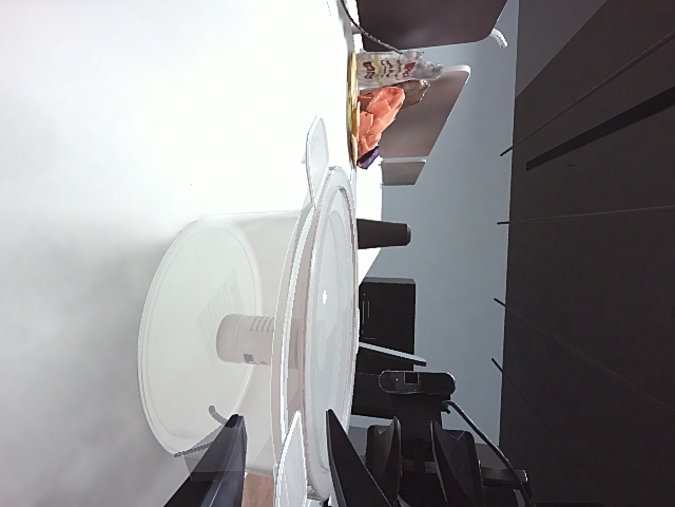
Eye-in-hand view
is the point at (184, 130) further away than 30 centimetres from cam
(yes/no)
no
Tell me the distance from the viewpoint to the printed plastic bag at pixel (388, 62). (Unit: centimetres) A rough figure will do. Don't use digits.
eighty-six centimetres
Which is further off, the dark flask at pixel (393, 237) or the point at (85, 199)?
the dark flask at pixel (393, 237)
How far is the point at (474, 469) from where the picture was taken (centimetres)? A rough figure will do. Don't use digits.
twenty-nine centimetres
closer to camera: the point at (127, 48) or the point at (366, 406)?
the point at (127, 48)
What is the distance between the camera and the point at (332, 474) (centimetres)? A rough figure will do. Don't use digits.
eight centimetres
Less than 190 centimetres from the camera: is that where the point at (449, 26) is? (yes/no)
yes
